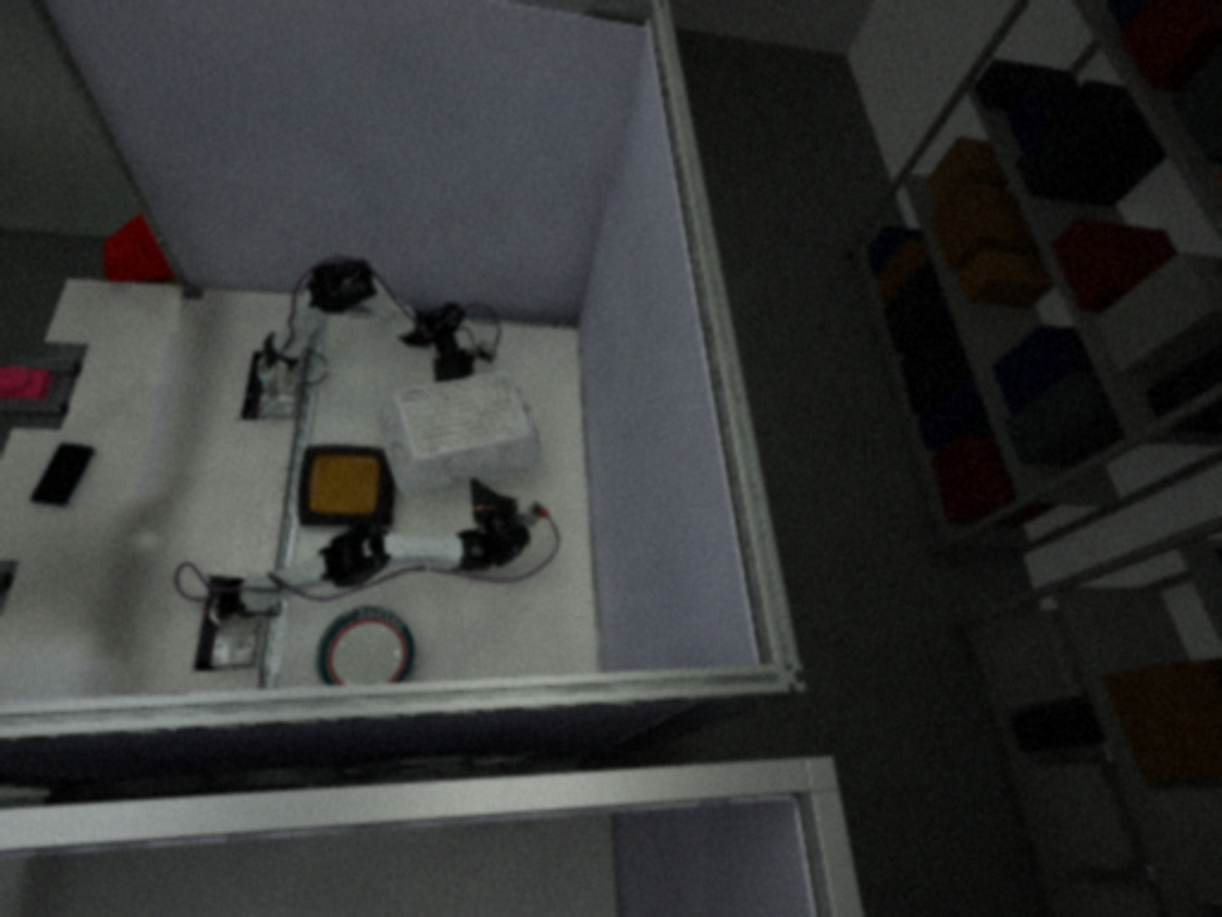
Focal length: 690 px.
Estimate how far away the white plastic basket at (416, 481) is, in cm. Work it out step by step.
Real size ≈ 35.3 cm
Edge pixels: (384, 448), (531, 416)
Size in pixels = √((531 - 384)² + (448 - 416)²) = 150 px
Depth = focal length × real size / size in pixels = 690 × 35.3 / 150 = 162.4 cm
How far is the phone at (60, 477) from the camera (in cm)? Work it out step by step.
Real size ≈ 15.6 cm
Edge pixels: (47, 505), (78, 444)
Size in pixels = √((78 - 47)² + (505 - 444)²) = 68 px
Depth = focal length × real size / size in pixels = 690 × 15.6 / 68 = 158.3 cm
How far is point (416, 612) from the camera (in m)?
1.60
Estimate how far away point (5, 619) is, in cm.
143.1
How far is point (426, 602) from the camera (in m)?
1.61
